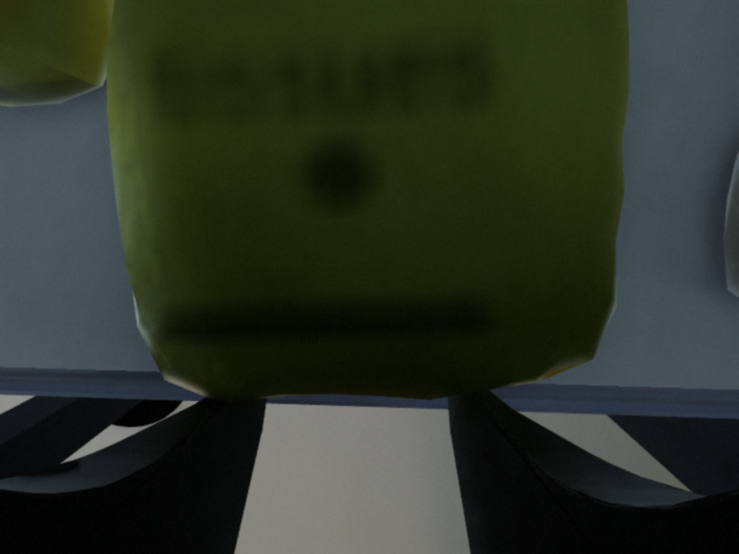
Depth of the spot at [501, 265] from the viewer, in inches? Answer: 3.9 inches.
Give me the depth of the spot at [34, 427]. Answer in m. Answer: 0.464 metres.
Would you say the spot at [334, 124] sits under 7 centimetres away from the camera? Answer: No.
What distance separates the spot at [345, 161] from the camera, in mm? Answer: 98 millimetres.
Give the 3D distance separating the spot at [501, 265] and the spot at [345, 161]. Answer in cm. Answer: 3.6 centimetres.
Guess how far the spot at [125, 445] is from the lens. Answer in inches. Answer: 3.4 inches.
